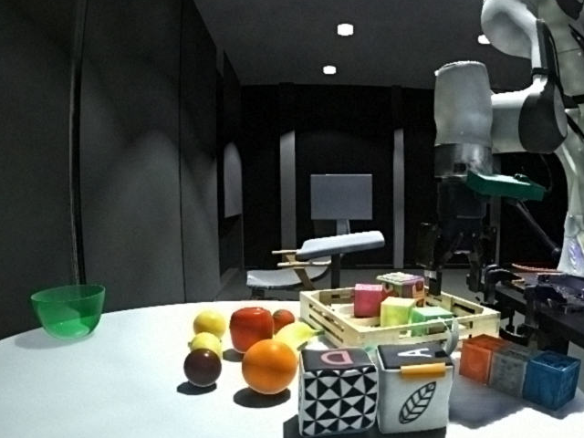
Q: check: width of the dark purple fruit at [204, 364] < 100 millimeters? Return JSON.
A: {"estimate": true}
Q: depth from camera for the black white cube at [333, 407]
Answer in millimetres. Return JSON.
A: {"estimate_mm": 407}
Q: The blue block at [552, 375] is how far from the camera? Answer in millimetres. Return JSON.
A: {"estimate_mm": 442}
